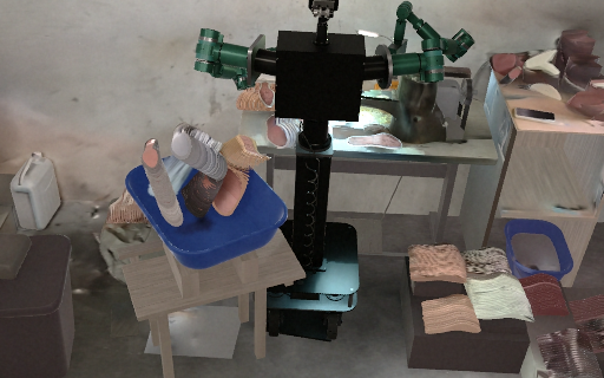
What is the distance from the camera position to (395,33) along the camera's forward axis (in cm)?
299.2

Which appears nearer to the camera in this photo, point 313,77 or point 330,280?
point 313,77

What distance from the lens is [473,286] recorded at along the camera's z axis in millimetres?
3207

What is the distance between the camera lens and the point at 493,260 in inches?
132.14

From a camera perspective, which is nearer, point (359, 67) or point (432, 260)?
point (359, 67)

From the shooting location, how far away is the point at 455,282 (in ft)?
10.806

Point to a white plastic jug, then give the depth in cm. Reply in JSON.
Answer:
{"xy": [33, 177], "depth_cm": 372.8}

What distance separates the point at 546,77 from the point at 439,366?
1426 millimetres

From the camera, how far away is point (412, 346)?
124.33 inches

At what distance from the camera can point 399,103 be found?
127.40 inches

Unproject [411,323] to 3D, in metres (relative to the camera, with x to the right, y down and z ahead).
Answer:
(0.491, 0.603, 3.222)

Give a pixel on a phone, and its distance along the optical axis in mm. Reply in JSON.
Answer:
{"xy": [533, 113], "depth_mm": 3143}

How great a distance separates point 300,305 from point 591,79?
5.451 feet

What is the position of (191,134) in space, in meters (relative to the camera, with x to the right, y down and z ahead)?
(-0.471, -0.234, 3.055)

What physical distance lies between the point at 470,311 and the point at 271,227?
101.1 centimetres

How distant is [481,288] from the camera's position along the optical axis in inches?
125.78

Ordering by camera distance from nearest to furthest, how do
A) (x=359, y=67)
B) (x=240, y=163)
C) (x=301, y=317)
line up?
(x=359, y=67) → (x=240, y=163) → (x=301, y=317)

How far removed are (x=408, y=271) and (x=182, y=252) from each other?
123.7cm

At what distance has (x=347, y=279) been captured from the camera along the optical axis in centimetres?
315.8

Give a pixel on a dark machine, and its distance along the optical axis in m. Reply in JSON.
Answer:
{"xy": [426, 113], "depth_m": 3.202}
